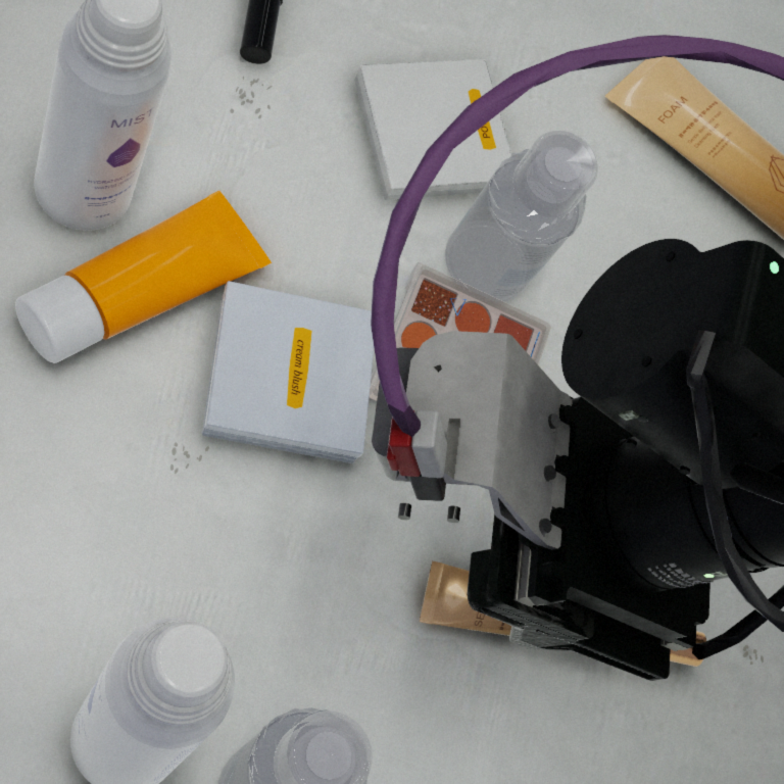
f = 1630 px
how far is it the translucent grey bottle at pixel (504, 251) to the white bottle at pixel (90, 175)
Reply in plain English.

It's about 7 inches.

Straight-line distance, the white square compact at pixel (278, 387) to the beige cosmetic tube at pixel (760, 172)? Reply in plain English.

The distance is about 11 inches.

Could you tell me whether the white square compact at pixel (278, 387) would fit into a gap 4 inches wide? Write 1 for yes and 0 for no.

1

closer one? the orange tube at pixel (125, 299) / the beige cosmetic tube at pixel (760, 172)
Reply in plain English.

The orange tube, by the look of it.

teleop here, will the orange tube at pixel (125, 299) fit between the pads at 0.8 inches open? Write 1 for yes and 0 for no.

0

